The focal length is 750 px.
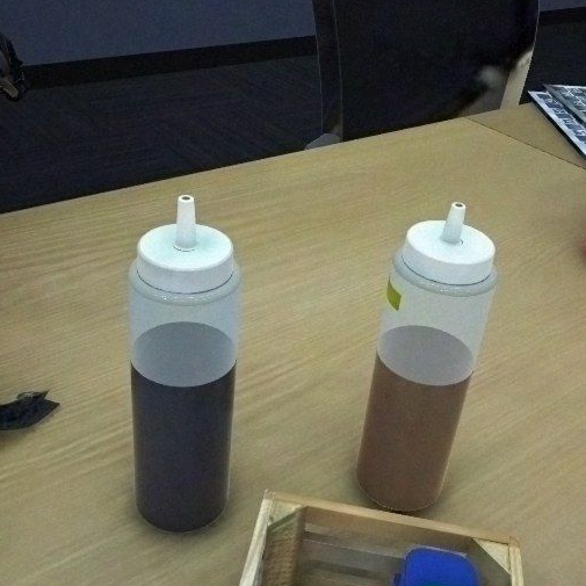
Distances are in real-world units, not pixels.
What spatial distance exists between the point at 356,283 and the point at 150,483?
279 millimetres

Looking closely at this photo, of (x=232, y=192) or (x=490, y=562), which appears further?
(x=232, y=192)

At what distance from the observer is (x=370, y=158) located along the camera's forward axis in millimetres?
816

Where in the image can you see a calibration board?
[550, 106]

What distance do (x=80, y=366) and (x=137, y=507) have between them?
0.13m

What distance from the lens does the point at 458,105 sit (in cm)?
120.8

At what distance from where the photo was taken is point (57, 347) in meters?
0.49

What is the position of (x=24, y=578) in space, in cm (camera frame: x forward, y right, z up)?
(35.2, -12.4, -13.1)

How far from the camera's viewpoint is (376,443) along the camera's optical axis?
387 mm

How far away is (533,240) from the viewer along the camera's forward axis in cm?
68.4

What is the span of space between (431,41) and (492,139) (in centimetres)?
30.8

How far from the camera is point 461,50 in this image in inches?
45.81

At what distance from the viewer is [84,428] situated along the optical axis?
43.6cm

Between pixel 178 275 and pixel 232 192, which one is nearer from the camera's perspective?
pixel 178 275

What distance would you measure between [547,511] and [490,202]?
397mm

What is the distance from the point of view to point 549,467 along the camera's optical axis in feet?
1.45

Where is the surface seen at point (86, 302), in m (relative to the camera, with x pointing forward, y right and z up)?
(0.541, -0.148, -0.007)

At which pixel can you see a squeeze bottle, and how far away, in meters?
(189, 462), 0.351 meters

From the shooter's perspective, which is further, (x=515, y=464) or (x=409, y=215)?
(x=409, y=215)
